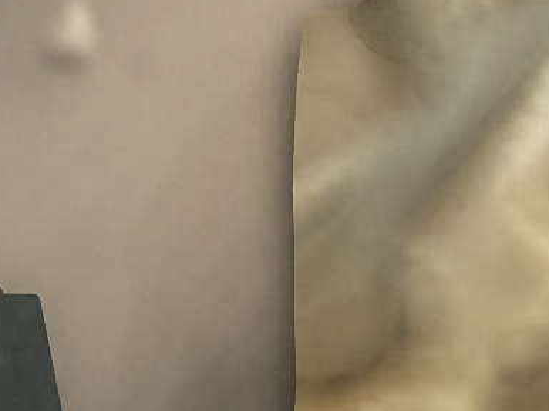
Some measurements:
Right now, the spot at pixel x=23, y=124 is 8.1 cm from the gripper tips.
